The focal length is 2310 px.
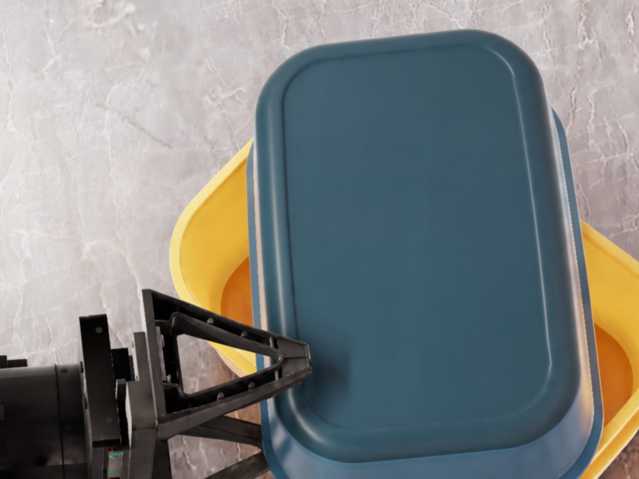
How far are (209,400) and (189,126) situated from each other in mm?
311

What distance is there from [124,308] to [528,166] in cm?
27.2

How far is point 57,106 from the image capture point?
132.0 centimetres

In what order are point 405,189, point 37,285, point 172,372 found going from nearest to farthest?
1. point 172,372
2. point 405,189
3. point 37,285

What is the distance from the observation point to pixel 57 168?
1302mm

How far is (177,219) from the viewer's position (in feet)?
4.201

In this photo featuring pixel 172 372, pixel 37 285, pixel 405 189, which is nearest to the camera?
pixel 172 372

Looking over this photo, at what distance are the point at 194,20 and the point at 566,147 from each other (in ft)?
0.895

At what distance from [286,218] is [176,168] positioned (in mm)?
213

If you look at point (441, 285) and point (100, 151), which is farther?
point (100, 151)

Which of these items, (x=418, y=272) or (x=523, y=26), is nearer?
(x=418, y=272)

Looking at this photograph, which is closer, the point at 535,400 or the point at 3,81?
the point at 535,400

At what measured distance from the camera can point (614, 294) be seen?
1170 mm

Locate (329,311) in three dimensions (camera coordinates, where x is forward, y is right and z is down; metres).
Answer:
(1.071, 0.004, 0.033)

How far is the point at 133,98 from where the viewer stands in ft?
4.323

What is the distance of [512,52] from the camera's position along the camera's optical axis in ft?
3.688

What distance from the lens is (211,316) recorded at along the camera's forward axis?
3.410ft

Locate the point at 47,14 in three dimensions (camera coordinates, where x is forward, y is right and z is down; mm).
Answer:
(1348, -159, -131)

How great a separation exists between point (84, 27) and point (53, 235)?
135mm

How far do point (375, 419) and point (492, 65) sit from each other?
7.55 inches

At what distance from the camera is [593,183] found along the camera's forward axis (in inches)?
49.94

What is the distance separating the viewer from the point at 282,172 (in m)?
1.105

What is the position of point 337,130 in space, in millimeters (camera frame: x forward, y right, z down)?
(1114, 9, -52)
